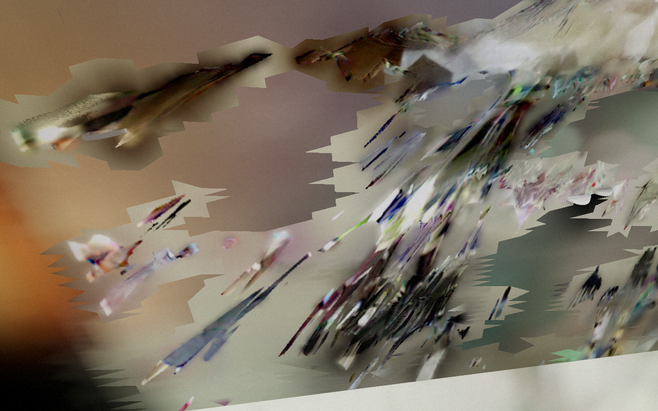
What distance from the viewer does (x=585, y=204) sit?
124.0 centimetres

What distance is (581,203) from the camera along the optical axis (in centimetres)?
124.0

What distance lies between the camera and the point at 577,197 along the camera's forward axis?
4.112 feet

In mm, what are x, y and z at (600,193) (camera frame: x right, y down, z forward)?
(733, -33, 1248)

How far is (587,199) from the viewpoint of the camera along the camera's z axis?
1.24 meters

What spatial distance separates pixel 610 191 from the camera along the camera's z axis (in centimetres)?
124.2

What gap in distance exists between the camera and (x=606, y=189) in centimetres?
125.2

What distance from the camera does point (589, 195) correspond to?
49.31 inches

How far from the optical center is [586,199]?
1240mm

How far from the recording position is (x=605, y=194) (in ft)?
4.08
